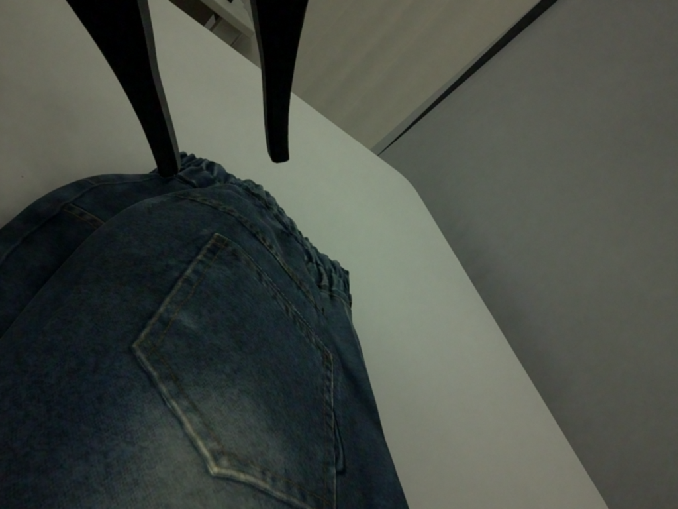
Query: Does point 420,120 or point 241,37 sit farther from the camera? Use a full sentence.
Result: Of point 420,120 and point 241,37, the one farther from the camera is point 241,37.
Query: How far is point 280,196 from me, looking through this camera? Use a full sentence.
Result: The distance between the lens and point 280,196 is 582 mm.
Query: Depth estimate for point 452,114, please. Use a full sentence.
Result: The distance from the camera to point 452,114 comes out to 1014 mm.
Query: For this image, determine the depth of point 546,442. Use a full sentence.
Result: The camera is separated from point 546,442 by 607 mm.
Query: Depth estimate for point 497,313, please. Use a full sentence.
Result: Point 497,313 sits 820 mm from the camera.
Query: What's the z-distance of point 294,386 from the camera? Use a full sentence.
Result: In this image, the depth of point 294,386 is roughly 310 mm.
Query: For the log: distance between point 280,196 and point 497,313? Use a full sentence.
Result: The distance separating point 280,196 and point 497,313 is roughly 339 mm.
